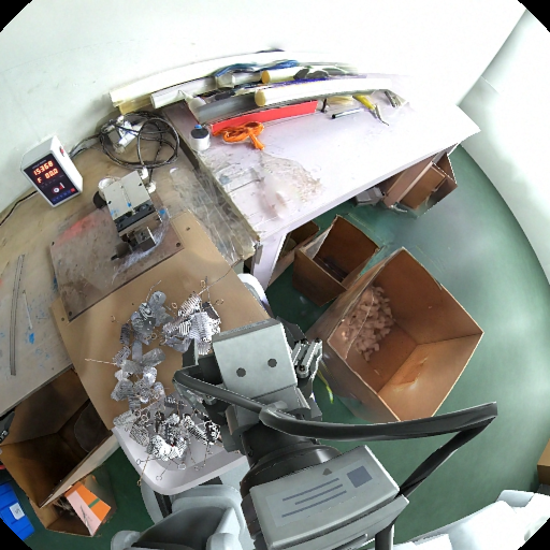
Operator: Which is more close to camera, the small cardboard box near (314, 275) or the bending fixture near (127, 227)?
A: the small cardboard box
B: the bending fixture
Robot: B
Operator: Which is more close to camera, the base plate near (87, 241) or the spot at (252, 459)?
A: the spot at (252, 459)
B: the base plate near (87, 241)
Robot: A
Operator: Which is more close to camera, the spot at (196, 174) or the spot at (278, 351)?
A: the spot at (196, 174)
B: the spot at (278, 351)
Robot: B
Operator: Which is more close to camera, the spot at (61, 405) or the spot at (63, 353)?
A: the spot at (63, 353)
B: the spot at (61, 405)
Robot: A
